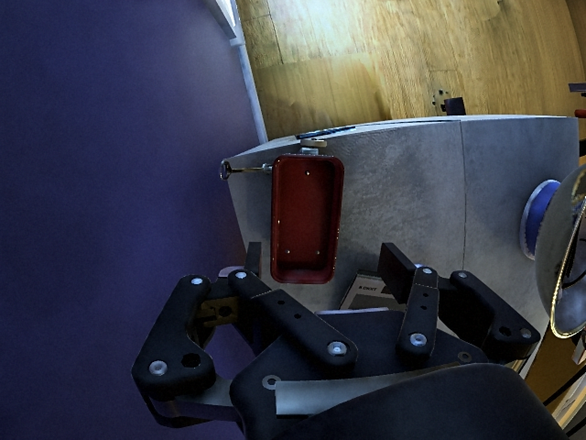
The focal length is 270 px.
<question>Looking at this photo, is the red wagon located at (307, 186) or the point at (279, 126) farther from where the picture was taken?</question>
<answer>point at (279, 126)</answer>
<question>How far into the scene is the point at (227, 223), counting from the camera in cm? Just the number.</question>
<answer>33.8</answer>
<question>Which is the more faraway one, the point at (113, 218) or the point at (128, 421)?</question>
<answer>point at (113, 218)</answer>
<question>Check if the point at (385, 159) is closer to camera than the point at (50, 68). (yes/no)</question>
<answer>No.</answer>
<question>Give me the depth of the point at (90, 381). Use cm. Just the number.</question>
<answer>7.8</answer>
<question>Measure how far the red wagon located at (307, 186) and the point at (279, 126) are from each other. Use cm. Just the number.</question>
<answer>78.6</answer>
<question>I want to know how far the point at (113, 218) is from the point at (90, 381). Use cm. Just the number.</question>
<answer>8.3</answer>
